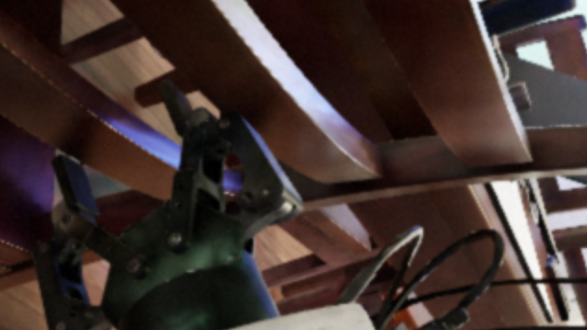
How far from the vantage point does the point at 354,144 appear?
1.615ft

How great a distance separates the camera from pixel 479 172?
0.528m

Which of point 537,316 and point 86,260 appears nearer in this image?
point 86,260

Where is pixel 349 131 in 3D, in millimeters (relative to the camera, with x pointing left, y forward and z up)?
(-33, 486, 20)

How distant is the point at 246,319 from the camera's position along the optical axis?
35.8cm

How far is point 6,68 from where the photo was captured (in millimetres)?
378

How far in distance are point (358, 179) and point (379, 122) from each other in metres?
0.091

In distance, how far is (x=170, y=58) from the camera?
0.370 m

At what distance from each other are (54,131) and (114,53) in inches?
57.45

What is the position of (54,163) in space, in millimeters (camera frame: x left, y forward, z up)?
(131, 455, 1)

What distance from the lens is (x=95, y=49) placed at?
1.552m

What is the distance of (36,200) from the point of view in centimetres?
65.6

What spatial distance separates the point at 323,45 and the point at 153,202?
171 millimetres

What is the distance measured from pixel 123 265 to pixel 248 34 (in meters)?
0.129

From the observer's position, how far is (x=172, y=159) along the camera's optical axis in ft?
1.603
